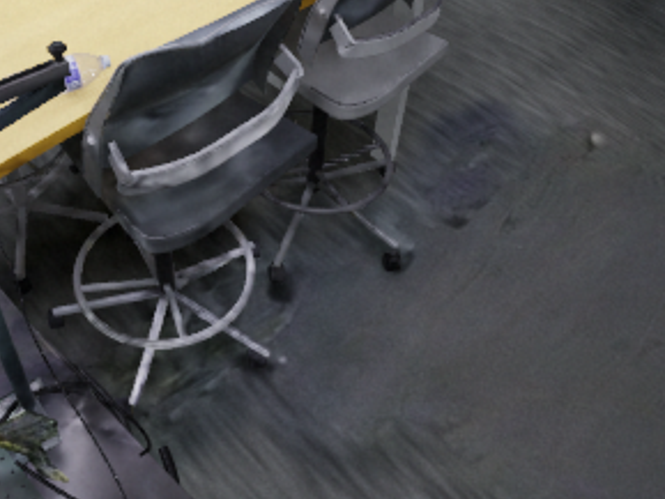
true distance the tall chair at <194, 132> to the point at <173, 143> (m):
0.06
true distance the point at <125, 426> to the point at <353, 83> (m):
1.13
true distance the point at <201, 70> to the point at <74, 49> (m):
0.28
